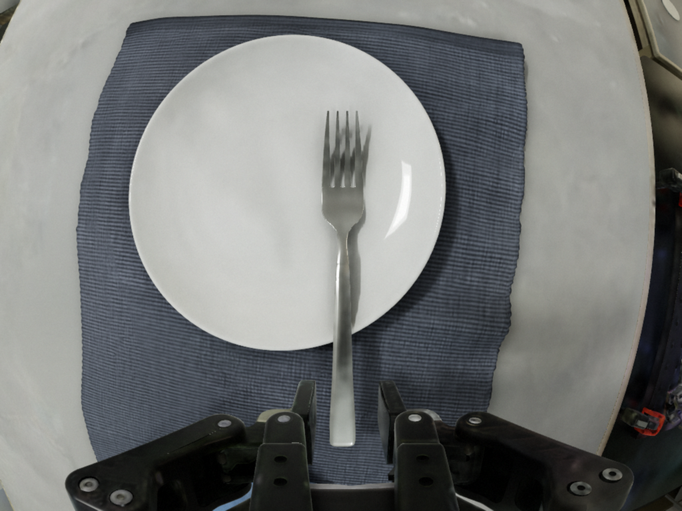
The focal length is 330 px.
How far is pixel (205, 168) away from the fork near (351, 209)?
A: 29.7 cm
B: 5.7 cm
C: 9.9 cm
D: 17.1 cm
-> C: 9.9 cm
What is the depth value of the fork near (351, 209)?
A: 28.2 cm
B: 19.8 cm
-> B: 19.8 cm
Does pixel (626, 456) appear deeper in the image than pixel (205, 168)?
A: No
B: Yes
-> B: Yes
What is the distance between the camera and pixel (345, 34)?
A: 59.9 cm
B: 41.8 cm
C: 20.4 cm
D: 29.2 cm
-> C: 20.4 cm
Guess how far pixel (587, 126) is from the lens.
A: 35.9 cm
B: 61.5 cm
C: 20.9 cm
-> C: 20.9 cm
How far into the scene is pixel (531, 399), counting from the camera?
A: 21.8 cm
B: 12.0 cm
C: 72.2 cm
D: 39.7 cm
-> A: 21.8 cm
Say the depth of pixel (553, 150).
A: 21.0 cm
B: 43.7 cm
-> A: 21.0 cm
